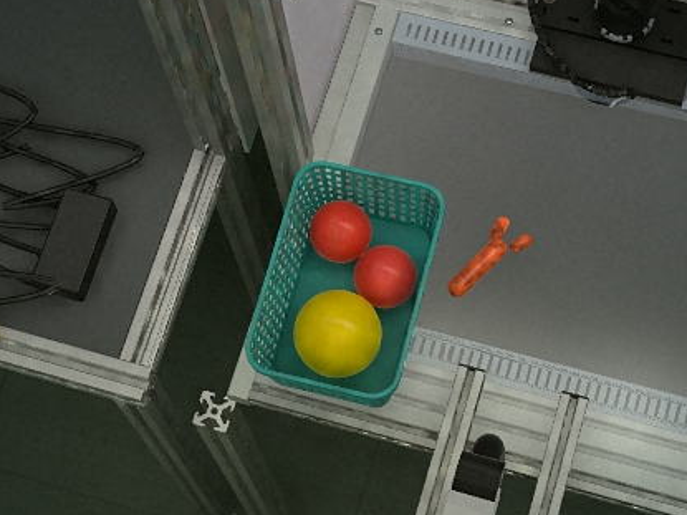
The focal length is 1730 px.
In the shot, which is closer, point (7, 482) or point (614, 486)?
point (614, 486)

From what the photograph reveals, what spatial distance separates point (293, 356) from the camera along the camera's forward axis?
6.306 feet

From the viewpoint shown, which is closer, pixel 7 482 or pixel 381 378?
pixel 381 378

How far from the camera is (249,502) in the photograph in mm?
2330

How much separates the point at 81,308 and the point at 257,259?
42.4 centimetres

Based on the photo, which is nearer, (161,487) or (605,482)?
(605,482)

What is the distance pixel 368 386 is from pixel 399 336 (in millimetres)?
67

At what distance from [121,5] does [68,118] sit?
15.8 cm

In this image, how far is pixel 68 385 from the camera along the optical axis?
195.8 cm

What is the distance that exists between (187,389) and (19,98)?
2.674ft

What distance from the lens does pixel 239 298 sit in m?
2.758

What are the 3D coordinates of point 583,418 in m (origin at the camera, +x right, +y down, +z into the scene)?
(0.256, 0.171, 1.851)

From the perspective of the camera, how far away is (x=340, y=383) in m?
1.908

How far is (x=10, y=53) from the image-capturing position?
81.92 inches

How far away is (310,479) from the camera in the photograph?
2649 millimetres

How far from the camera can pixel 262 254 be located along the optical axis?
2.343 meters

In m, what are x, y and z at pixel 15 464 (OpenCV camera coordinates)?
(-0.511, 0.323, 2.690)
